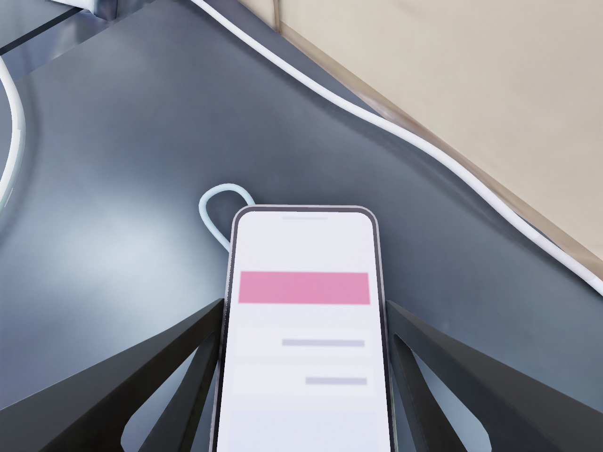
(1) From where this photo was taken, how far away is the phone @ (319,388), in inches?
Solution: About 3.8 inches.
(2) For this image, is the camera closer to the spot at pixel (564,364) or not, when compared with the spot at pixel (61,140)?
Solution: Yes
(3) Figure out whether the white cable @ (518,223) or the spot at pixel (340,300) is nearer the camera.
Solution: The spot at pixel (340,300) is nearer.
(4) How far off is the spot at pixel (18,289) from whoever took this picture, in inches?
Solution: It's about 6.3 inches away.
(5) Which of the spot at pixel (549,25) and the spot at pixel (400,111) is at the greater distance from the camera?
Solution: The spot at pixel (400,111) is further.
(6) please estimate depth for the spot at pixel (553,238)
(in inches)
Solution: It's roughly 6.8 inches from the lens.
